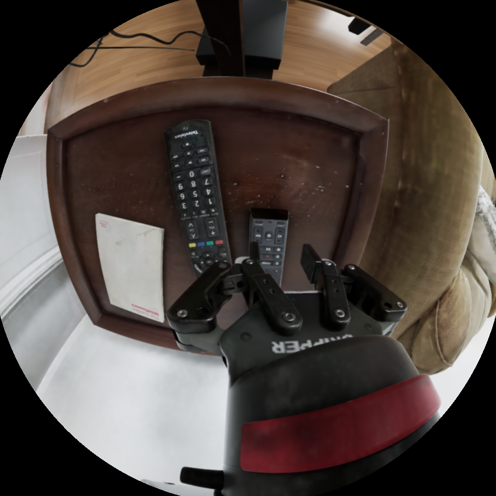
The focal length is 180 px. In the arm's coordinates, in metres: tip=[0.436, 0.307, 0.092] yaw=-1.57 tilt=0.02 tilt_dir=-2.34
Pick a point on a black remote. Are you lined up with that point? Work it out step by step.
Black remote: pixel (189, 138)
Spot straight below the gripper: (274, 236)
Error right in the image ≈ -0.092 m
Error up in the image ≈ 0.108 m
Image right, in the arm's axes = (cos(yaw), sin(yaw)) = (cos(-1.57), sin(-1.57)) = (0.001, -1.000)
Image up, in the arm's axes = (-sin(yaw), cos(yaw)) = (1.000, 0.001)
Move = error right × image right + error up × image up = -0.092 × (0.001, -1.000) + 0.108 × (1.000, 0.001) = (0.108, 0.092) m
Target = tip + move = (0.436, 0.307) + (0.108, 0.092) = (0.544, 0.399) m
Length of the move = √(0.108² + 0.092²) = 0.142 m
Lined up (within 0.02 m)? 0.142 ≥ 0.02, so no
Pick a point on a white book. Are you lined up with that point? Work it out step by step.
White book: pixel (135, 264)
Spot straight below the gripper: (274, 236)
Error right in the image ≈ -0.198 m
Error up in the image ≈ -0.050 m
Image right, in the arm's axes = (cos(yaw), sin(yaw)) = (cos(-1.57), sin(-1.57)) = (0.001, -1.000)
Image up, in the arm's axes = (-sin(yaw), cos(yaw)) = (1.000, 0.001)
Move = error right × image right + error up × image up = -0.198 × (0.001, -1.000) + (-0.050) × (1.000, 0.001) = (-0.050, 0.198) m
Target = tip + move = (0.436, 0.307) + (-0.050, 0.198) = (0.386, 0.505) m
Length of the move = √((-0.050)² + 0.198²) = 0.204 m
Lined up (within 0.02 m)? 0.204 ≥ 0.02, so no
